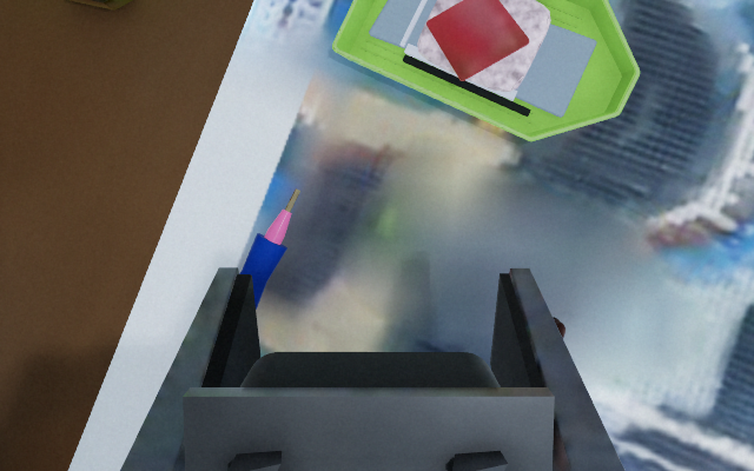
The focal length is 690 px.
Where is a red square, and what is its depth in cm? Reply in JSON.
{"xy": [477, 33], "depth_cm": 21.2}
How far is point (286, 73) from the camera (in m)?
0.236
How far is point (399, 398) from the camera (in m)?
0.050
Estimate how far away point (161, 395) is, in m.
0.112
